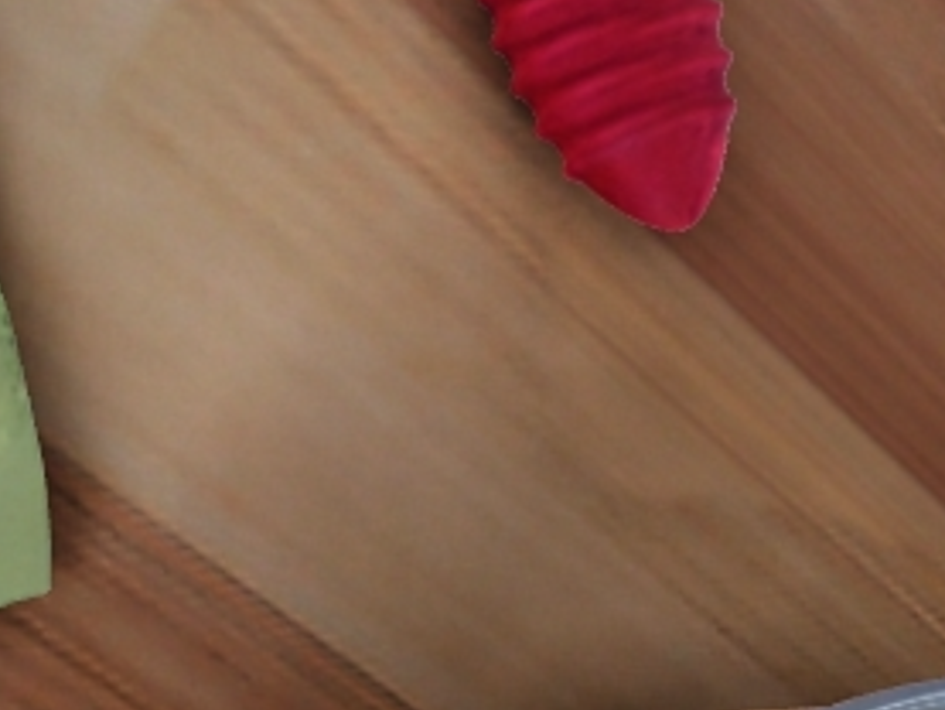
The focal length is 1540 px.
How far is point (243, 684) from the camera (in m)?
0.16
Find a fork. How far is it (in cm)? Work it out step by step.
Location: (581, 1)
Opposite edges: (512, 72), (719, 41)
Size in the image = √((719 − 512)² + (72 − 41)²) = 209 px
True size ≈ 2.2 cm
Distance = focal length × true size / size in the image = 1540 × 2.2 / 209 = 16.2 cm
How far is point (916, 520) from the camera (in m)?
0.19
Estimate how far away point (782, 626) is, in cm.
18.6
